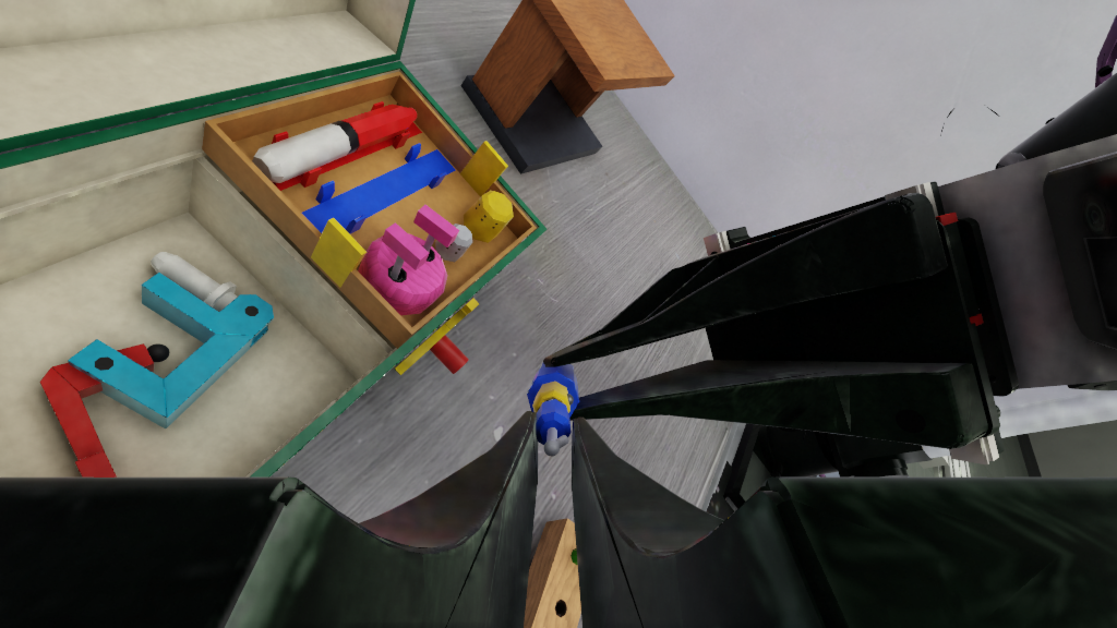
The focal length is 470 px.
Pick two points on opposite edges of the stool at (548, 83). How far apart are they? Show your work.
True span ≈ 19.2 cm
Endpoints: (487, 125), (639, 22)
Apparent span = sqrt((639 - 487)^2 + (125 - 22)^2) = 184 px
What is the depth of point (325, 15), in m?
0.296
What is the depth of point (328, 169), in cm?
27.3
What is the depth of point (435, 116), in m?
0.320
